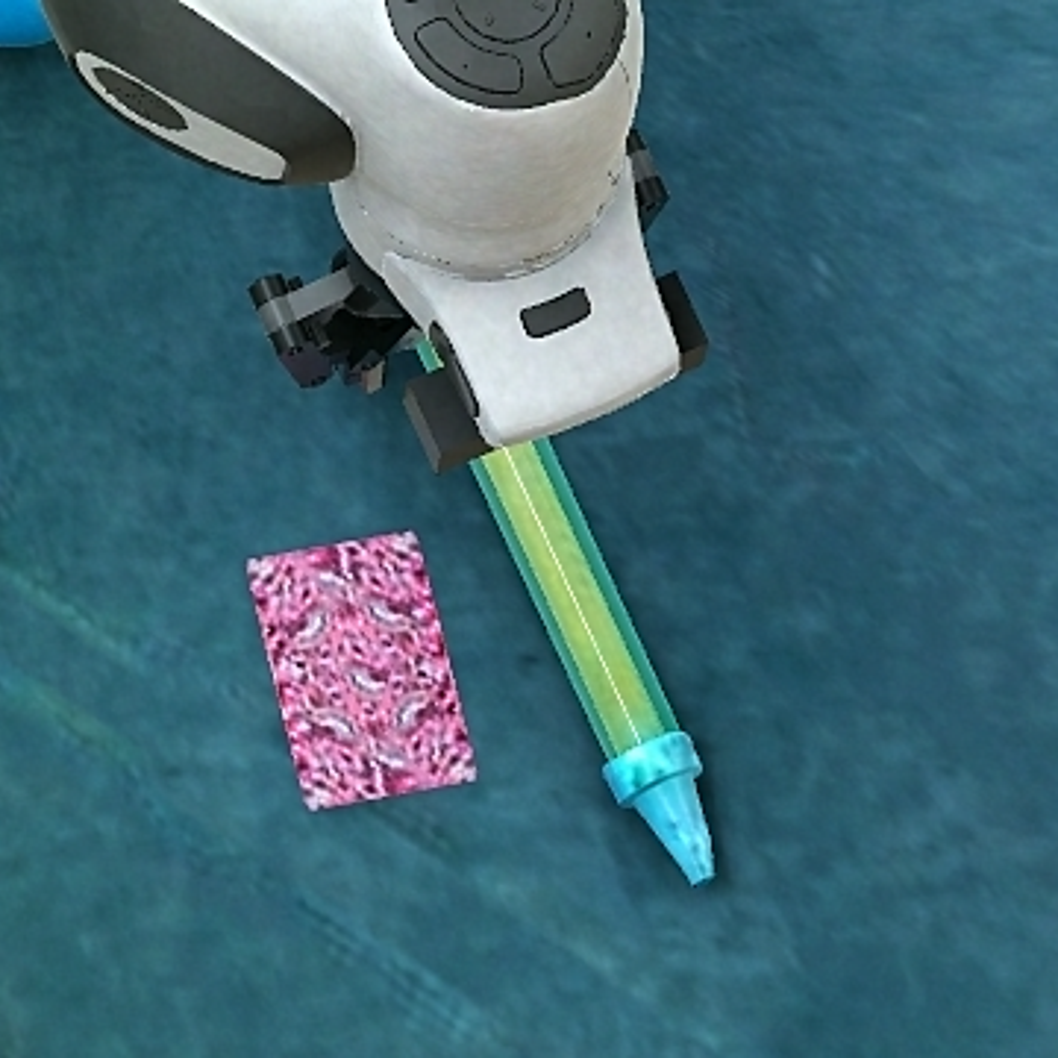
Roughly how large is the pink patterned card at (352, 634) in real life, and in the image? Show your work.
Actual span ≈ 8.7 cm
Opposite edges: (330, 546), (393, 796)
Span in the image = √((393 − 330)² + (796 − 546)²) = 258 px
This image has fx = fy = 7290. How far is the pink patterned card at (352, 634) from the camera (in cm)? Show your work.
Depth = focal length × actual span ÷ span in the image = 7290 × 8.7 ÷ 258 = 245.8 cm
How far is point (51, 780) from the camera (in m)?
2.38
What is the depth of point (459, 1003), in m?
2.37
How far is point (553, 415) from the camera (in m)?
2.20
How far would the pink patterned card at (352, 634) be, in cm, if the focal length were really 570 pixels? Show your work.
Depth = focal length × actual span ÷ span in the image = 570 × 8.7 ÷ 258 = 19.2 cm
